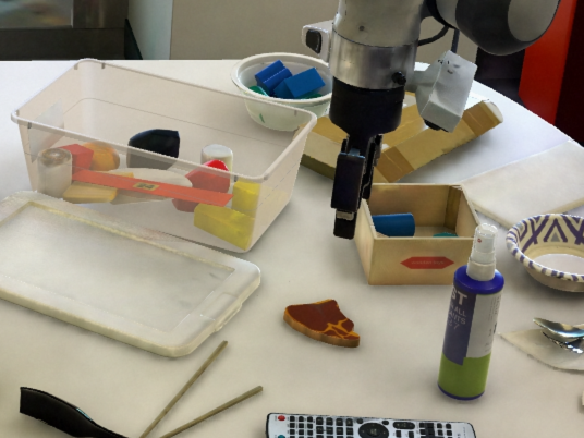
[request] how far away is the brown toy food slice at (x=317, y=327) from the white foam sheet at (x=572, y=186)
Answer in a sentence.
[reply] I'd say 0.50 m.
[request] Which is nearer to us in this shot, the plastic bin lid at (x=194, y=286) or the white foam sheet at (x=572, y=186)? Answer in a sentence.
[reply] The closer one is the plastic bin lid.
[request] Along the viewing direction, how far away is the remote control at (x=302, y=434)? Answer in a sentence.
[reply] It's 1.58 m away.
